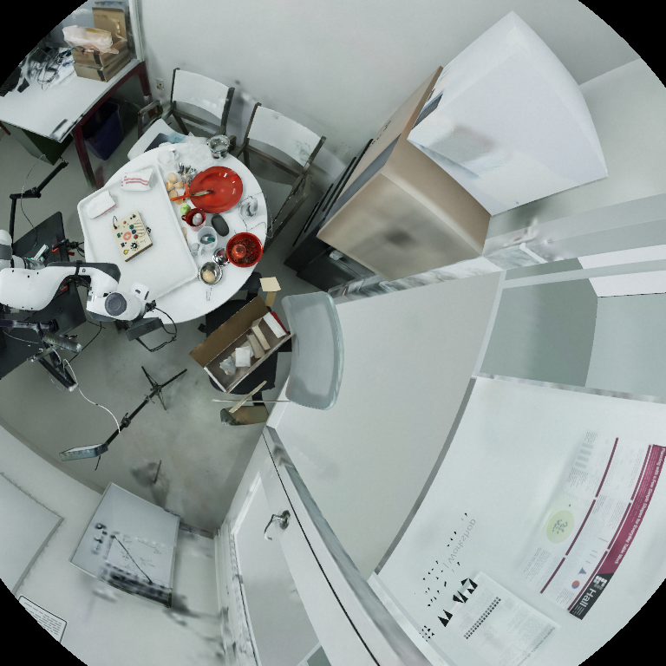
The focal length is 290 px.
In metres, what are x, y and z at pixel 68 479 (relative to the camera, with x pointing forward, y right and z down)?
(1.266, -1.971, 1.091)

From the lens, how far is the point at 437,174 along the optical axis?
674mm

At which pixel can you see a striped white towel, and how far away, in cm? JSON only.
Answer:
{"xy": [146, 179], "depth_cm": 96.2}

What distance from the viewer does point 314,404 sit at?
109.7cm

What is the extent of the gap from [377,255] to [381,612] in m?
1.14

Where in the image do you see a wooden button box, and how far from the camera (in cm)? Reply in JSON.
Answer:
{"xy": [137, 239], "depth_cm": 99.4}

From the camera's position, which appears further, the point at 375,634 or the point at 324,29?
the point at 324,29

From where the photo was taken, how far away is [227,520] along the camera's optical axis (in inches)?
67.85

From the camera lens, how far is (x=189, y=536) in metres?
1.59

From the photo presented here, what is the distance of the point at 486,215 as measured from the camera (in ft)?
2.44

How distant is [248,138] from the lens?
1.39 metres

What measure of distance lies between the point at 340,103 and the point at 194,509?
9.372 feet

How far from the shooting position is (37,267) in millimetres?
739

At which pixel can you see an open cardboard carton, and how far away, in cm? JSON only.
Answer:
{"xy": [222, 370], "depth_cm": 139.5}

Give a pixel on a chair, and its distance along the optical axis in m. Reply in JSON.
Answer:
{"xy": [270, 120], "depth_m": 1.256}

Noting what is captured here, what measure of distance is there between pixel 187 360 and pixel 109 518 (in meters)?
1.28

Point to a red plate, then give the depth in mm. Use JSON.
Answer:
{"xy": [225, 184], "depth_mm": 1153}

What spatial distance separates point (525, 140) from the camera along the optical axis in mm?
447

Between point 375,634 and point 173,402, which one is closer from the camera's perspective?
point 375,634

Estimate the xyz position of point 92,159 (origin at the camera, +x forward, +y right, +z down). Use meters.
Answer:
(1.398, -1.937, -1.399)

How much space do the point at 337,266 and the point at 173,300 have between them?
84.7 cm

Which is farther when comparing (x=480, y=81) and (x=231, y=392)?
(x=231, y=392)
